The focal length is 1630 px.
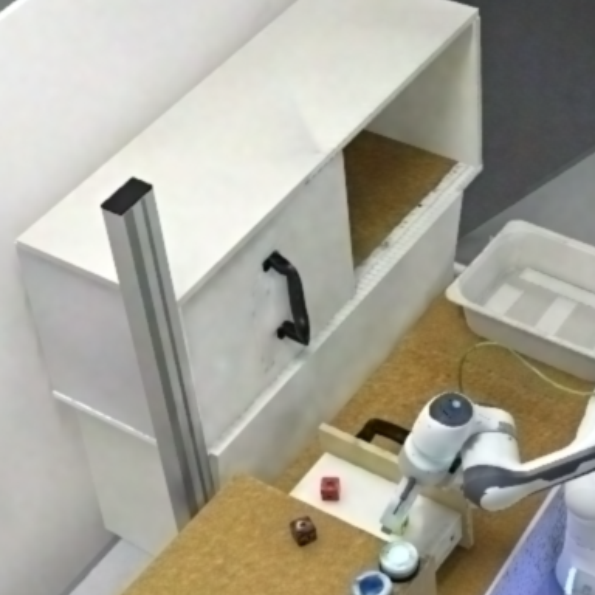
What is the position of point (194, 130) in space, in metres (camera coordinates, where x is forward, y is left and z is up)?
(3.037, 0.191, 0.309)

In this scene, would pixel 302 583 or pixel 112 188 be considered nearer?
pixel 302 583

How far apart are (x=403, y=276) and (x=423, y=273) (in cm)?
10.0

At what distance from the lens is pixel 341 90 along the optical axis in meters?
3.090

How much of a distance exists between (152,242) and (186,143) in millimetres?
519

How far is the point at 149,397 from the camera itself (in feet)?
8.983

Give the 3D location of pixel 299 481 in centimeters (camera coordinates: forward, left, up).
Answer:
(321.0, -0.5, -36.3)

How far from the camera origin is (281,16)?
129.93 inches

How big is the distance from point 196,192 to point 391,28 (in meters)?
0.601

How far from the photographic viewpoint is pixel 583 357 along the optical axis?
3.281m

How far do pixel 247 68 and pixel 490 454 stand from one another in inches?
37.71

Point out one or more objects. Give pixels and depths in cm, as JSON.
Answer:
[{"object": "white button", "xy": [391, 557], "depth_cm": 273.1}, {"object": "white plastic bin", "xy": [564, 310], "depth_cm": 348.3}]

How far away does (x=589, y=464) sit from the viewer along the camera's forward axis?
263.9cm

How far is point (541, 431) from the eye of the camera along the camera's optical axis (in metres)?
3.245

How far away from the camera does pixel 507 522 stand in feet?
10.122

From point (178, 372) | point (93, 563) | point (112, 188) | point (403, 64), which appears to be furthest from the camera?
point (93, 563)

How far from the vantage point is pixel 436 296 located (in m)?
3.565

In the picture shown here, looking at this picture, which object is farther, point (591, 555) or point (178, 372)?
point (591, 555)
